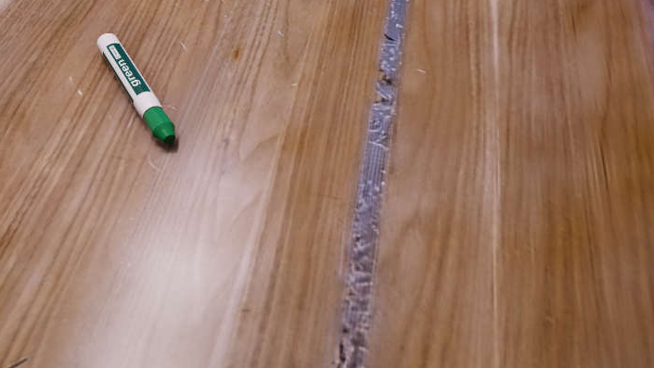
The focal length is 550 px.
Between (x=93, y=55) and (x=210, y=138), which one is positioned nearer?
(x=210, y=138)

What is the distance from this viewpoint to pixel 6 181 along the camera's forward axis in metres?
0.39

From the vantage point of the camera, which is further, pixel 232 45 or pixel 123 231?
pixel 232 45

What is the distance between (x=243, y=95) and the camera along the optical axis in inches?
18.18

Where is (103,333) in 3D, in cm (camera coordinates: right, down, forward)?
(-13.6, 9.1, 33.7)

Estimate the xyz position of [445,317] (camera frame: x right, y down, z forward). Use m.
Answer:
(0.078, 0.088, 0.368)

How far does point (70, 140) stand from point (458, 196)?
0.30m

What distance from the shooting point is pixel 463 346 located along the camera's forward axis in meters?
0.36

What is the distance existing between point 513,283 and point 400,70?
21.4 cm

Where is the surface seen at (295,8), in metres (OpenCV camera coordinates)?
(-0.031, -0.169, 0.534)

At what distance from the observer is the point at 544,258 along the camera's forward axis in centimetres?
40.2

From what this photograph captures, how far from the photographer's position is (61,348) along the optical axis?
1.081 feet

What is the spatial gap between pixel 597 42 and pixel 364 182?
0.31m

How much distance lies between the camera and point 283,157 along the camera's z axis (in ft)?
1.41

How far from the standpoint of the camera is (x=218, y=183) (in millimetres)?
409

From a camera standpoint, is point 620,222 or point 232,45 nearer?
point 620,222

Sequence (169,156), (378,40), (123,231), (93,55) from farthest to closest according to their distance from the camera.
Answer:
(378,40), (93,55), (169,156), (123,231)

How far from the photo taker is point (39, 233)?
37.1 centimetres

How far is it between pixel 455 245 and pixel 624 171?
17.2cm

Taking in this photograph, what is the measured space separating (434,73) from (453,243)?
0.17 m

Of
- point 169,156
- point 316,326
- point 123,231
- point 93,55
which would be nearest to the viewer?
point 316,326

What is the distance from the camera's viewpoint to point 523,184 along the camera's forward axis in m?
0.44

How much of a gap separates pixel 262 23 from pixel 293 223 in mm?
218
